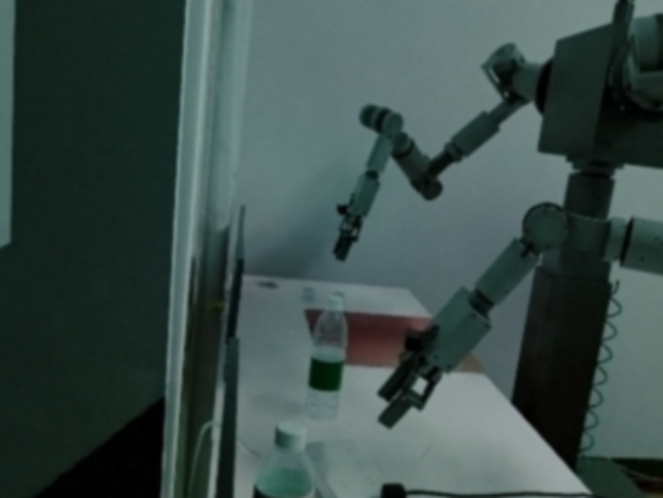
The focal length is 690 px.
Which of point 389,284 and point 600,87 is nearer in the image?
point 600,87

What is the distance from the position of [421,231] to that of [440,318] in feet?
4.913

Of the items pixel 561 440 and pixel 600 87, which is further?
pixel 561 440

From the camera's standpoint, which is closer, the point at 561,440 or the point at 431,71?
the point at 561,440

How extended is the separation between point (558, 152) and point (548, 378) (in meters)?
0.497

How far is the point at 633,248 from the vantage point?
88.0 centimetres

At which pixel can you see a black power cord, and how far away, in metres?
[394, 490], 0.915 metres

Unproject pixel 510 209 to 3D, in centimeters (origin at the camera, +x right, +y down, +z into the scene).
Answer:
(65.2, -14.3, 249.7)

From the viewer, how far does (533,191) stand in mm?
2497

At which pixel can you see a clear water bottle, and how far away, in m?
(318, 403), 1.218 m

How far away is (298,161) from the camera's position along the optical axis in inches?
92.88

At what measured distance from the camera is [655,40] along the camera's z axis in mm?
992

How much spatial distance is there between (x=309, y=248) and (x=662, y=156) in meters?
1.321

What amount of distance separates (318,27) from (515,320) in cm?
126.6

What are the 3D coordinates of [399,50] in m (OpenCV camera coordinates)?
(0.231, -0.663, 2.341)

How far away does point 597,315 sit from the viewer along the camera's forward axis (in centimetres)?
147.4

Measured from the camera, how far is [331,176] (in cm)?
238.3

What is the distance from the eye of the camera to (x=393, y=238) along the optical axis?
2.453m

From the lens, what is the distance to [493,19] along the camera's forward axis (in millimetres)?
2366

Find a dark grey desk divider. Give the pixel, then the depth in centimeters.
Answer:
[226, 463], 53.7 centimeters
